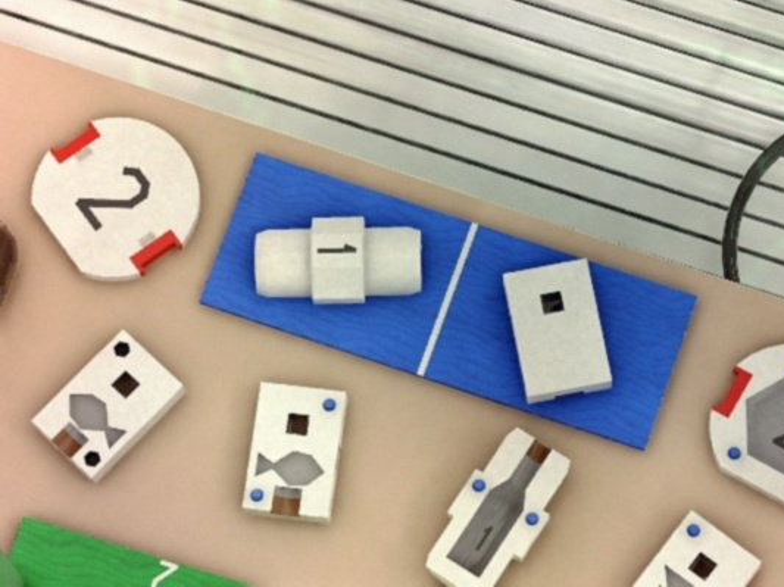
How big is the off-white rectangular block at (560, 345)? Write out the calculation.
True span: about 10.2 cm
Endpoints: (544, 266), (570, 394)
Apparent span = sqrt((570 - 544)^2 + (394 - 266)^2) = 131 px
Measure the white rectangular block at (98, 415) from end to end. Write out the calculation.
True span: about 10.1 cm
Endpoints: (62, 452), (155, 359)
Apparent span = sqrt((155 - 62)^2 + (452 - 359)^2) = 132 px
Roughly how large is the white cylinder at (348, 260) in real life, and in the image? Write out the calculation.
True span: about 12.9 cm
Endpoints: (254, 263), (420, 258)
Apparent span = sqrt((420 - 254)^2 + (263 - 258)^2) = 166 px
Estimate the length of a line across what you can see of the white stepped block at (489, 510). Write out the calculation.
True span: about 6.7 cm
Endpoints: (461, 491), (535, 540)
Apparent span = sqrt((535 - 461)^2 + (540 - 491)^2) = 89 px
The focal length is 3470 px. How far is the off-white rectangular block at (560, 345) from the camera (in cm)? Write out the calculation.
Depth = focal length * true span / apparent span = 3470 * 10.2 / 131 = 270.2 cm
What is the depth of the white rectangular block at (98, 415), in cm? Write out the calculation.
Depth = focal length * true span / apparent span = 3470 * 10.1 / 132 = 265.5 cm
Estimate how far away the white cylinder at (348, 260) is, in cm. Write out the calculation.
Depth = focal length * true span / apparent span = 3470 * 12.9 / 166 = 269.7 cm
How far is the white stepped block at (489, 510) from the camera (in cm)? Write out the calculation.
Depth = focal length * true span / apparent span = 3470 * 6.7 / 89 = 261.2 cm
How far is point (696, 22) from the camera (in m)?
2.932
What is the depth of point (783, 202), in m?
2.880
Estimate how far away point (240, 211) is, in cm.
272.9
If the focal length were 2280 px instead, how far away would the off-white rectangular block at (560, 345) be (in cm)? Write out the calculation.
Depth = focal length * true span / apparent span = 2280 * 10.2 / 131 = 177.5 cm
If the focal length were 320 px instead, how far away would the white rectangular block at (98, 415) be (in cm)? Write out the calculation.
Depth = focal length * true span / apparent span = 320 * 10.1 / 132 = 24.5 cm
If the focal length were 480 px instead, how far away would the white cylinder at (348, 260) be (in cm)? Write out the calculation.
Depth = focal length * true span / apparent span = 480 * 12.9 / 166 = 37.3 cm
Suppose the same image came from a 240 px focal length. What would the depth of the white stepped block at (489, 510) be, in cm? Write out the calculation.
Depth = focal length * true span / apparent span = 240 * 6.7 / 89 = 18.1 cm
